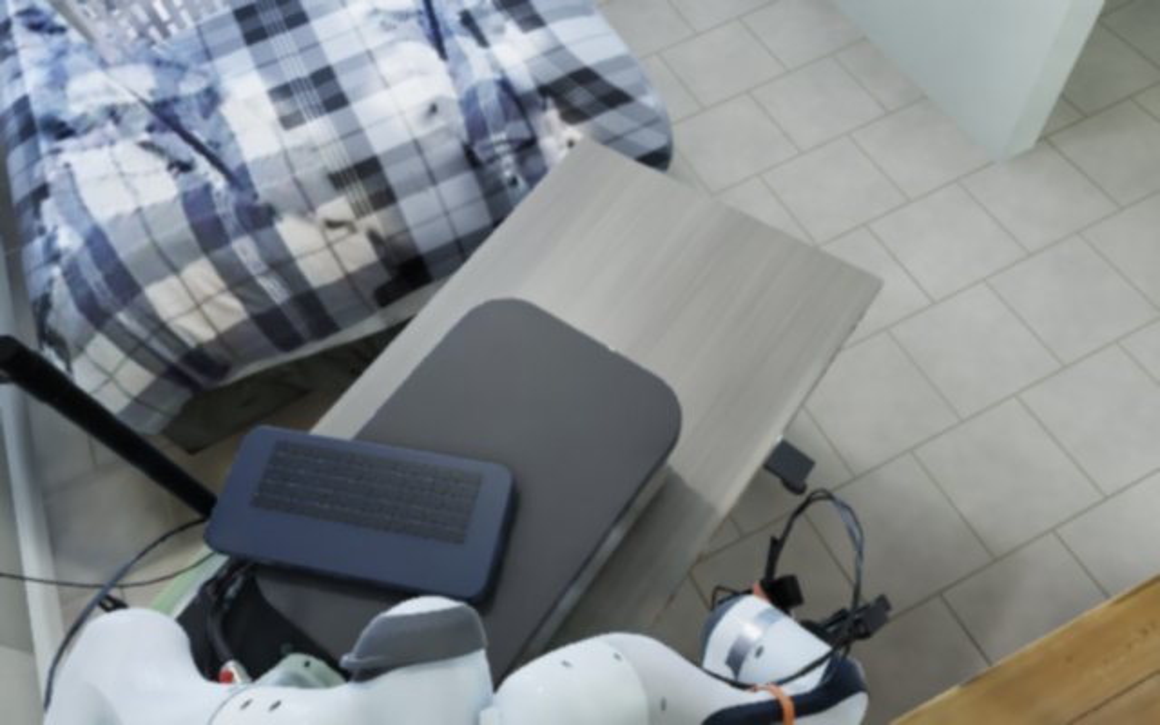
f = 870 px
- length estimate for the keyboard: 0.37 m.
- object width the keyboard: 0.17 m.
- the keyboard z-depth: 1.08 m.
